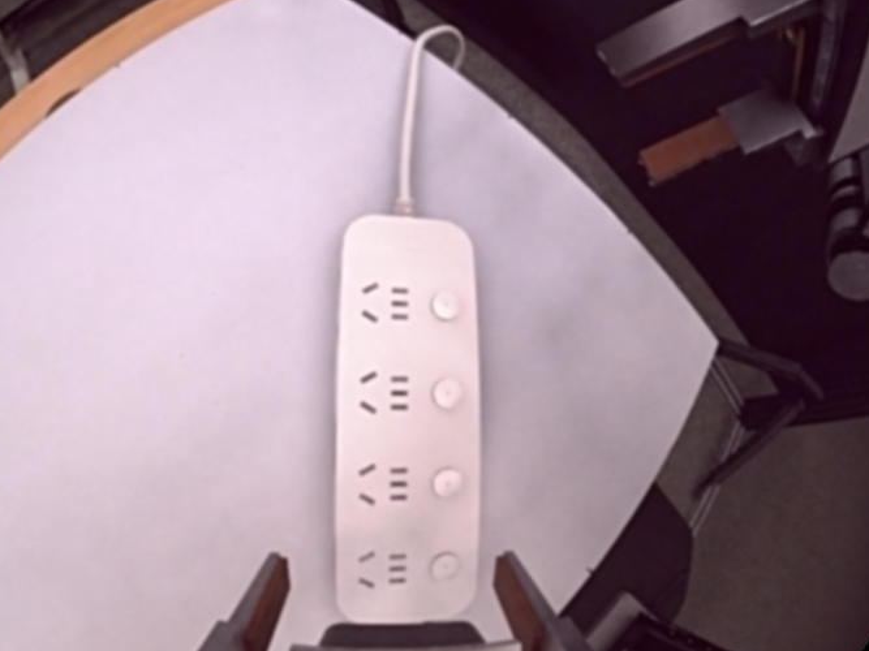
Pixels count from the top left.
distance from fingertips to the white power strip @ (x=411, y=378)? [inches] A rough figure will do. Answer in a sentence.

Measured at the fingertips, my distance to the white power strip @ (x=411, y=378) is 3in.

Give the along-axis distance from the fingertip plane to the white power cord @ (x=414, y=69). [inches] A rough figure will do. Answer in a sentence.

The gripper's remaining advance to be level with the white power cord @ (x=414, y=69) is 5in.

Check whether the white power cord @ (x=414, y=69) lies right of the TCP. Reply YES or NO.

YES

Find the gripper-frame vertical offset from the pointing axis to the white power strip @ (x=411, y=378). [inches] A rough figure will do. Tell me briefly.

Move the gripper 3in up.

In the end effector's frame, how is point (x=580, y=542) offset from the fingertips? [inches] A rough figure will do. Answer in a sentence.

It's 5in to the right, 2in down and 3in forward in the gripper's frame.

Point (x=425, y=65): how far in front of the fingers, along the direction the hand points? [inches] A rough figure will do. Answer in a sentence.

Only counting the approach direction, point (x=425, y=65) is forward of the fingertip plane by 6in.

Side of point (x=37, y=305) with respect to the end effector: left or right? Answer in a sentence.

For alignment with point (x=37, y=305), the direction of travel is left.

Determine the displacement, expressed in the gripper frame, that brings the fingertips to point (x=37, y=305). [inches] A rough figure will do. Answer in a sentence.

It's 9in to the left, 4in up and 2in forward in the gripper's frame.

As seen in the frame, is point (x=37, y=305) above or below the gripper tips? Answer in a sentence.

Point (x=37, y=305) appears above the gripper tips in the frame.

